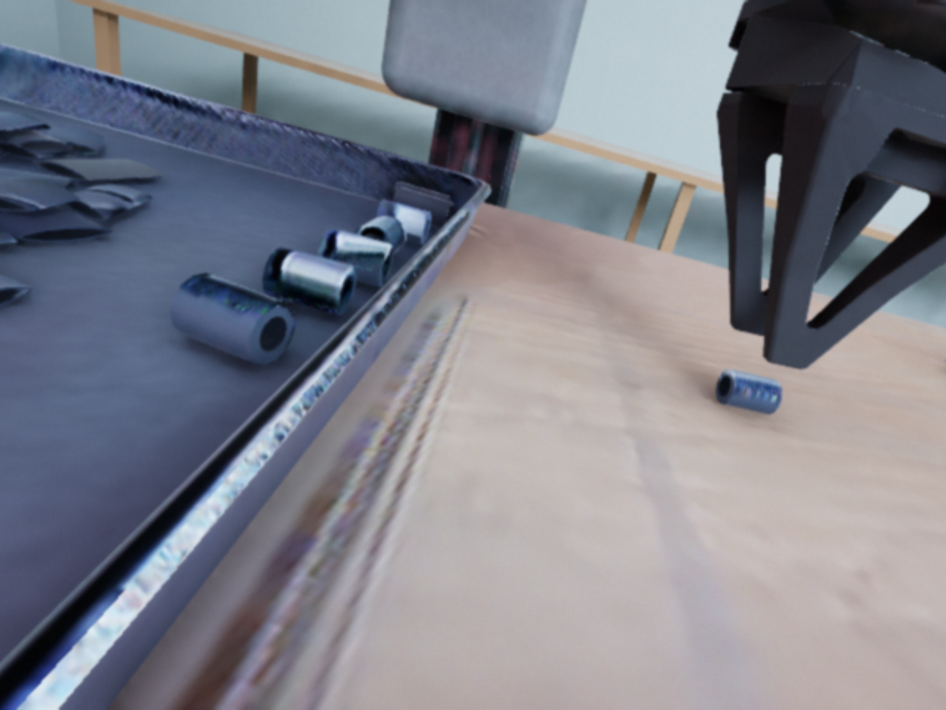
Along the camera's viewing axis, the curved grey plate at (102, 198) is 19cm out.
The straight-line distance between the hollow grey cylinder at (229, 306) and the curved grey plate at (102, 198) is 11cm.
